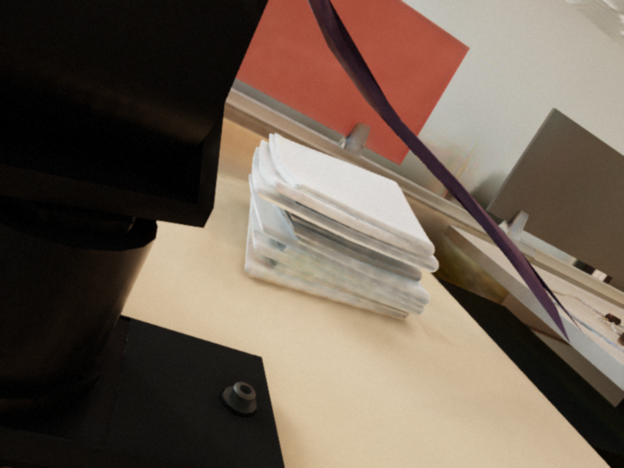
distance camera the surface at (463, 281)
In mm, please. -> 1320
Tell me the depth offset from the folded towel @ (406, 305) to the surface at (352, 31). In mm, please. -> 609
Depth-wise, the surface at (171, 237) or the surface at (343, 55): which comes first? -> surface at (343, 55)
